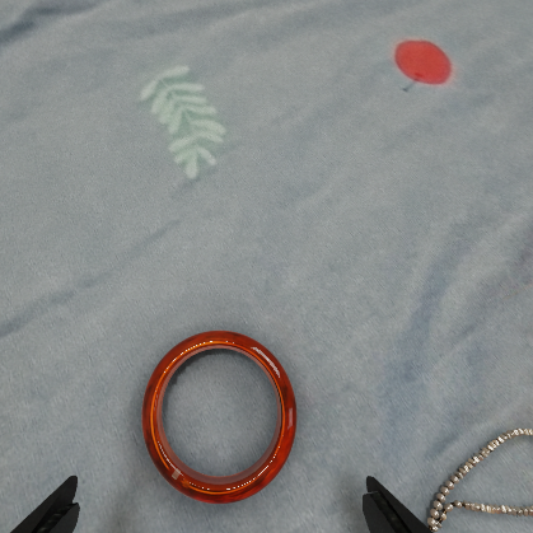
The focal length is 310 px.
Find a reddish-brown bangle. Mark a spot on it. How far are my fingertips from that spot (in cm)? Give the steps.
Where the fingertips would meet: at (221, 456), depth: about 11.8 cm
Reddish-brown bangle: at (201, 486), depth: about 13.7 cm
Ahead = object depth - fingertip depth = 13.7 - 11.8 = 1.9 cm
Right of the fingertips: about -0.9 cm
Down from the fingertips: about 2.5 cm
Distance = sqrt(ahead^2 + right^2 + down^2) = sqrt(1.9^2 + (-0.9)^2 + 2.5^2) = 3.3 cm
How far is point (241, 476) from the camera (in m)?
0.14
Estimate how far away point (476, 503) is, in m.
0.15
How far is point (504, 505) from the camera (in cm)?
14.7
